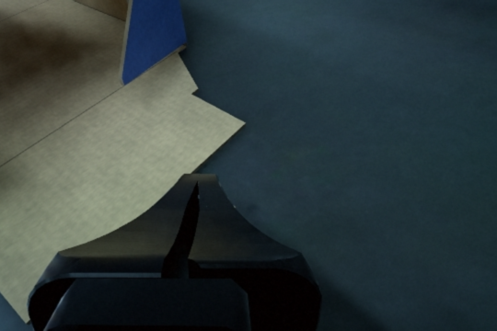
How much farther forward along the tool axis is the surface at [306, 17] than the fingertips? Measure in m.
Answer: 0.197 m
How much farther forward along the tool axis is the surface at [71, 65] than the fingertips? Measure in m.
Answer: 0.152 m
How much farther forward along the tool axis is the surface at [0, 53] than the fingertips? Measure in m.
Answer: 0.177 m
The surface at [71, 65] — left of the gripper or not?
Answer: yes
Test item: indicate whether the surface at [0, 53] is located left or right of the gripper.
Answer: left
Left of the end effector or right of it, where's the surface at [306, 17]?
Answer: right
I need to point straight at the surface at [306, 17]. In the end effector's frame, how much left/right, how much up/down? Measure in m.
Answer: right by 0.080 m, then up by 0.056 m
